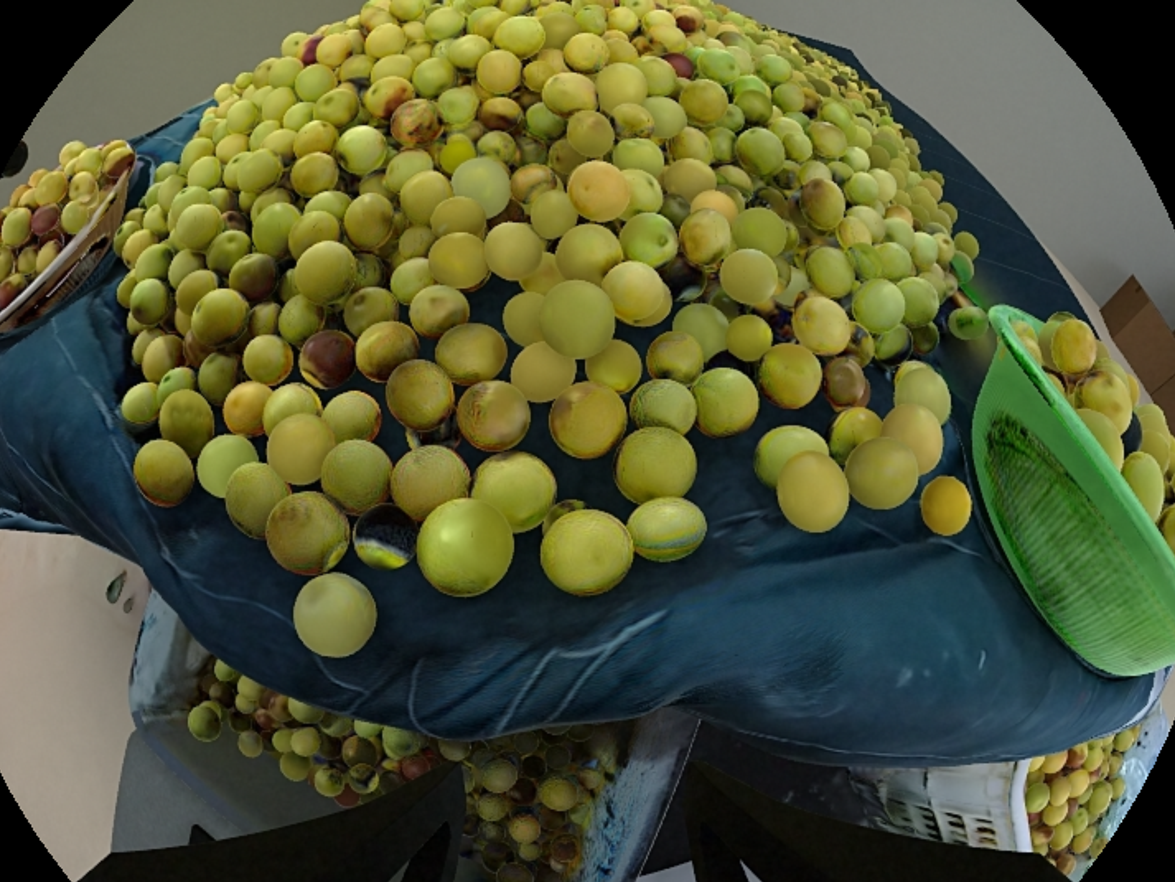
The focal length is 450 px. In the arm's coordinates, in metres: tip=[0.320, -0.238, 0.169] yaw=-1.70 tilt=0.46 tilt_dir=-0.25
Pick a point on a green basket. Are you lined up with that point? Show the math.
Green basket: pixel (1039, 441)
Spot straight below the gripper: (560, 725)
Gap right in the image ≈ 0.212 m
Gap up in the image ≈ 0.093 m
Image right, in the arm's axes = (cos(yaw), sin(yaw)) = (cos(-1.70), sin(-1.70)) = (-0.129, -0.992)
Image up, in the arm's axes = (-sin(yaw), cos(yaw)) = (0.992, -0.129)
Move = gap right × image right + gap up × image up = 0.212 × (-0.129, -0.992) + 0.093 × (0.992, -0.129) = (0.065, -0.222) m
Goal = tip + move = (0.320, -0.238) + (0.065, -0.222) = (0.385, -0.460) m
Distance to move = √(0.065² + (-0.222)²) = 0.231 m
Lined up (within 0.02 m)? 0.231 ≥ 0.02, so no
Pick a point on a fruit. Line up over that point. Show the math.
Fruit: pixel (163, 487)
Spot straight below the gripper: (560, 725)
Gap right in the image ≈ -0.188 m
Gap up in the image ≈ 0.084 m
Image right, in the arm's axes = (cos(yaw), sin(yaw)) = (cos(-1.70), sin(-1.70)) = (-0.129, -0.992)
Image up, in the arm's axes = (-sin(yaw), cos(yaw)) = (0.992, -0.129)
Move = gap right × image right + gap up × image up = -0.188 × (-0.129, -0.992) + 0.084 × (0.992, -0.129) = (0.108, 0.176) m
Goal = tip + move = (0.320, -0.238) + (0.108, 0.176) = (0.428, -0.062) m
Distance to move = √(0.108² + 0.176²) = 0.206 m
Lined up before the move (within 0.02 m)? 0.206 ≥ 0.02, so no
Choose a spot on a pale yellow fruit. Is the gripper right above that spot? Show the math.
Pale yellow fruit: pixel (332, 622)
Spot straight below the gripper: (560, 725)
Gap right in the image ≈ -0.080 m
Gap up in the image ≈ 0.037 m
Image right, in the arm's axes = (cos(yaw), sin(yaw)) = (cos(-1.70), sin(-1.70)) = (-0.129, -0.992)
Image up, in the arm's axes = (-sin(yaw), cos(yaw)) = (0.992, -0.129)
Move = gap right × image right + gap up × image up = -0.080 × (-0.129, -0.992) + 0.037 × (0.992, -0.129) = (0.047, 0.075) m
Goal = tip + move = (0.320, -0.238) + (0.047, 0.075) = (0.367, -0.163) m
Distance to move = √(0.047² + 0.075²) = 0.089 m
Lined up (within 0.02 m)? 0.089 ≥ 0.02, so no
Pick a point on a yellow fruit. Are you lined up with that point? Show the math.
Yellow fruit: pixel (880, 465)
Spot straight below the gripper: (560, 725)
Gap right in the image ≈ 0.129 m
Gap up in the image ≈ 0.095 m
Image right, in the arm's axes = (cos(yaw), sin(yaw)) = (cos(-1.70), sin(-1.70)) = (-0.129, -0.992)
Image up, in the arm's axes = (-sin(yaw), cos(yaw)) = (0.992, -0.129)
Move = gap right × image right + gap up × image up = 0.129 × (-0.129, -0.992) + 0.095 × (0.992, -0.129) = (0.078, -0.140) m
Goal = tip + move = (0.320, -0.238) + (0.078, -0.140) = (0.398, -0.378) m
Distance to move = √(0.078² + (-0.140)²) = 0.160 m
Lined up (within 0.02 m)? 0.160 ≥ 0.02, so no
